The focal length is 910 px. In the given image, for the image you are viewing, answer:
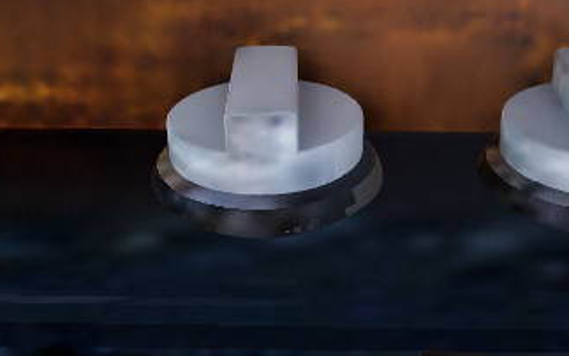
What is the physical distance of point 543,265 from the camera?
118 millimetres

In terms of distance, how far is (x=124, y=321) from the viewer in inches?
4.70

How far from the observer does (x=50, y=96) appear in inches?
5.98

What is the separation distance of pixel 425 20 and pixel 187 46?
0.038 m

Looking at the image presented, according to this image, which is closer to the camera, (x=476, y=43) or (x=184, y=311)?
(x=184, y=311)

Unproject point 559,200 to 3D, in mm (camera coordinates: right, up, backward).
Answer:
(37, -3, -122)

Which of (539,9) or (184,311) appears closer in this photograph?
(184,311)

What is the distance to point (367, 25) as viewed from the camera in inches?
5.65

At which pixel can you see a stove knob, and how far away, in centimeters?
[247, 131], 11.9 centimeters

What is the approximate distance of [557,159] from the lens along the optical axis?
0.398ft

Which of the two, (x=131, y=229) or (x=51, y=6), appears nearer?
(x=131, y=229)

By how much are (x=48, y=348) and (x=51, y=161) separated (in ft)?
0.107

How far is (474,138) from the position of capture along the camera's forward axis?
0.147 metres

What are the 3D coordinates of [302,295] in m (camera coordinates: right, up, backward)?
(0.002, -0.015, -0.118)

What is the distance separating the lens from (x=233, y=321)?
11.8 cm

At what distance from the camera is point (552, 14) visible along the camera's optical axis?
0.463 feet

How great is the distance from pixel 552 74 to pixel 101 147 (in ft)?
0.240

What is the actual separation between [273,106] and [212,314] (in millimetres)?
28
